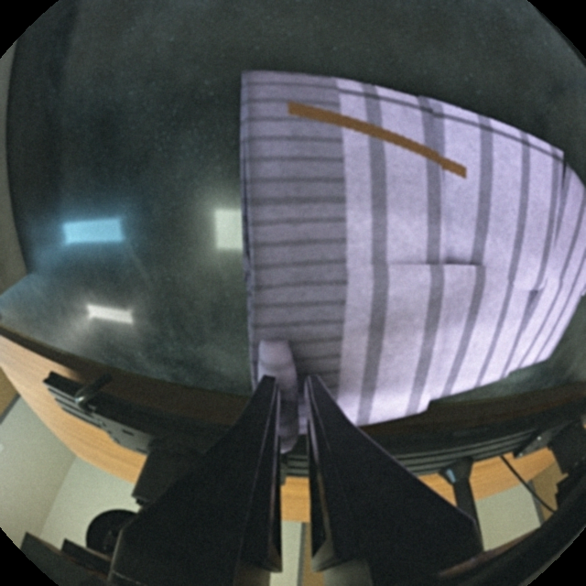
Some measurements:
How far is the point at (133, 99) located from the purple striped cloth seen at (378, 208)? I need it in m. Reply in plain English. Straight-line distance, the point at (133, 99) to the purple striped cloth seen at (378, 208): 0.135 m.
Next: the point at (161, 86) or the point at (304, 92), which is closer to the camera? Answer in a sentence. In this photo, of the point at (161, 86) and the point at (304, 92), the one closer to the camera is the point at (304, 92).
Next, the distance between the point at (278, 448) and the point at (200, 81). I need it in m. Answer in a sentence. A straight line from the point at (278, 448) to the point at (200, 81) would be 0.157 m long.
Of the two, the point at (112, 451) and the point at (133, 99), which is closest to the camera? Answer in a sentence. Measured from the camera, the closer of the point at (112, 451) and the point at (133, 99) is the point at (133, 99).
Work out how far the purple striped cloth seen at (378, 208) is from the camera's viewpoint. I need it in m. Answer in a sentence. Seen from the camera, the purple striped cloth seen at (378, 208) lies at a depth of 0.084 m.
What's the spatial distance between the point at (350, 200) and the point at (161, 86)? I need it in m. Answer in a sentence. The point at (350, 200) and the point at (161, 86) are 0.112 m apart.
